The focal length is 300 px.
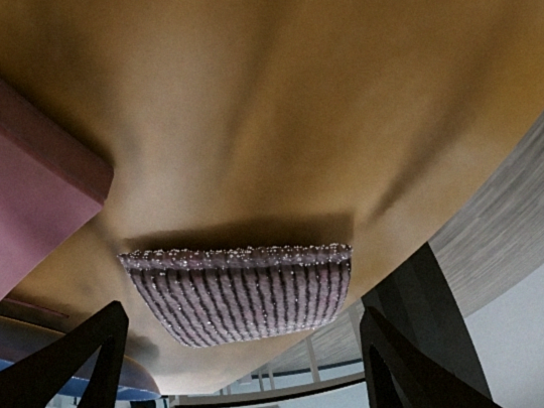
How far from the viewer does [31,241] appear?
0.245 ft

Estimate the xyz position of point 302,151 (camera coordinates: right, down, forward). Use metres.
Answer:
(0.009, -0.015, 0.085)

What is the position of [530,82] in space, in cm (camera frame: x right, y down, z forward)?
(9.6, -4.4, 7.5)

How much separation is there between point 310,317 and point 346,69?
10.7 centimetres

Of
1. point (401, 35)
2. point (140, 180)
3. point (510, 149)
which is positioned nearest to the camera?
point (401, 35)

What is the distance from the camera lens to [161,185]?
8.5cm

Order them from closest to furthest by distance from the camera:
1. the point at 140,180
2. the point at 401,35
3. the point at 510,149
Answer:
the point at 401,35 < the point at 140,180 < the point at 510,149

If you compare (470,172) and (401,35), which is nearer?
(401,35)

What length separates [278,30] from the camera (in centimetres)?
5.7

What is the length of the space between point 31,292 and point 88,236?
0.081 m

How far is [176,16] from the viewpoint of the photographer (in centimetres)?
5.0

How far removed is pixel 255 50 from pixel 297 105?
0.061ft

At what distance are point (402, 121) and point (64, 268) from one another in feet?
0.482

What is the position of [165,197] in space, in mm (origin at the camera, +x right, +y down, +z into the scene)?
(-33, -2, 89)

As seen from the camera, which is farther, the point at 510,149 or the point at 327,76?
the point at 510,149

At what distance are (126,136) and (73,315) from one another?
0.497 ft

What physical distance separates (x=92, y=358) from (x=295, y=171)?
0.184 metres

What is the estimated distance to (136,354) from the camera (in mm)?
234

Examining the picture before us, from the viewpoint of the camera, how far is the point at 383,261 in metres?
0.157

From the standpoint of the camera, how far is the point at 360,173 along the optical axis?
97 millimetres

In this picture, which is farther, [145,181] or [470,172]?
[470,172]

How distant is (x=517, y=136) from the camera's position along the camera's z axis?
96mm

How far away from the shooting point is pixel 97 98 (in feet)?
0.195
